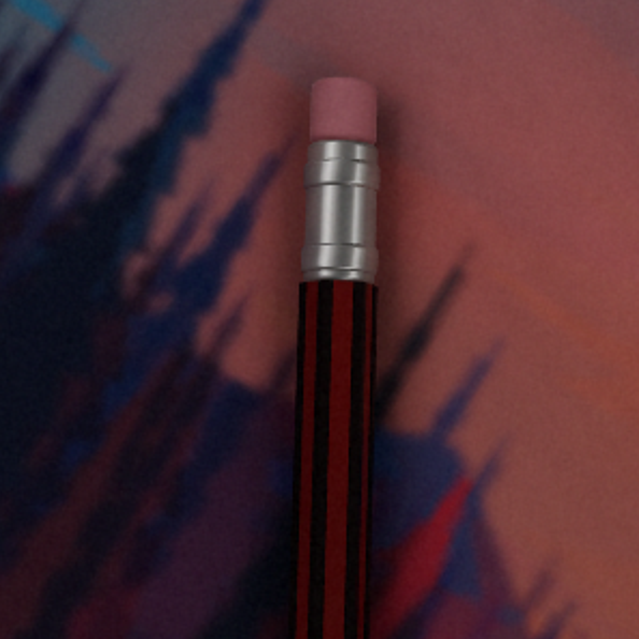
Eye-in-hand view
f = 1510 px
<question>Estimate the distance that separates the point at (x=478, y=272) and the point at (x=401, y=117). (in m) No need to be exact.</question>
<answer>Around 0.02 m, point to point.</answer>
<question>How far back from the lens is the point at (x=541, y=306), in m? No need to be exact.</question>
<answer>The camera is 0.16 m from the point at (x=541, y=306).</answer>
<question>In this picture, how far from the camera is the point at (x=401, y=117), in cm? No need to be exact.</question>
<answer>Depth: 16 cm.</answer>
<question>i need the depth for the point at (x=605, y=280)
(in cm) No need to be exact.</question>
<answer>Around 16 cm.</answer>
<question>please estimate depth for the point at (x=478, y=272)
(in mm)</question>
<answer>It's about 163 mm away.</answer>
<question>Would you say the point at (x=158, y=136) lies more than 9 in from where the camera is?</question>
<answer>nope</answer>
